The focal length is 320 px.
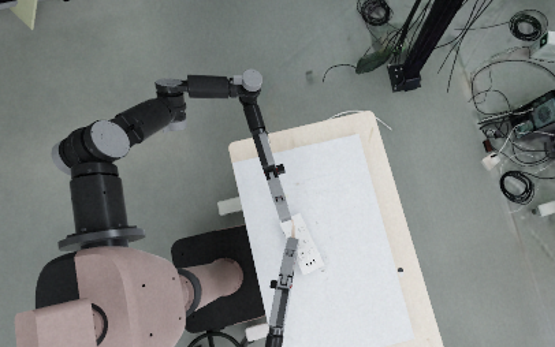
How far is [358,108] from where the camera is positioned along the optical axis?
2052 mm

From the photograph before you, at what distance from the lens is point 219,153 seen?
2.072 metres

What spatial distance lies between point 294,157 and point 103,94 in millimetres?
1587

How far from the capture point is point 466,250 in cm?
177.9

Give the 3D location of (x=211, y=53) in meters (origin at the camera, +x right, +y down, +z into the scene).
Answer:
(-0.416, -0.775, 2.233)

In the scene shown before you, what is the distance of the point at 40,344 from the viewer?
1.476ft

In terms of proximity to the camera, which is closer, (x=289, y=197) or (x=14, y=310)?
(x=289, y=197)

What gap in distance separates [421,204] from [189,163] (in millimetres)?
1472

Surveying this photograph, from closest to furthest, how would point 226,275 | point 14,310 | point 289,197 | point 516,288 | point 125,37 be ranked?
1. point 289,197
2. point 226,275
3. point 516,288
4. point 14,310
5. point 125,37

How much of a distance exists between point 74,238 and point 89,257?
0.206ft

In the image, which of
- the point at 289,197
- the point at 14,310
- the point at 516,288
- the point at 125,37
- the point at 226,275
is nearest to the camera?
the point at 289,197

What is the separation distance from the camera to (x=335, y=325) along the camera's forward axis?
108.7 cm

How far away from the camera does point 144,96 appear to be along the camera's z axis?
2207mm

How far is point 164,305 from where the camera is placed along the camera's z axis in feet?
2.489

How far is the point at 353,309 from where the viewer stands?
1094 mm

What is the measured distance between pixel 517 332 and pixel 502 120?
51.28 inches

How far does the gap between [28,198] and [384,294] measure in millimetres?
2168

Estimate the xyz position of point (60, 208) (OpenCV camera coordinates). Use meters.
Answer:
(-1.293, 0.222, 2.088)

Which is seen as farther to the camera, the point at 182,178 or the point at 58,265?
the point at 182,178

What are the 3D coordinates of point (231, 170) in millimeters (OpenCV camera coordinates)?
(-273, -15, 2039)

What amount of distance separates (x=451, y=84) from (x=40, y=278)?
7.411 feet

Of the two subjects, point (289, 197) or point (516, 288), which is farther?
point (516, 288)

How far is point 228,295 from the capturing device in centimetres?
162.1
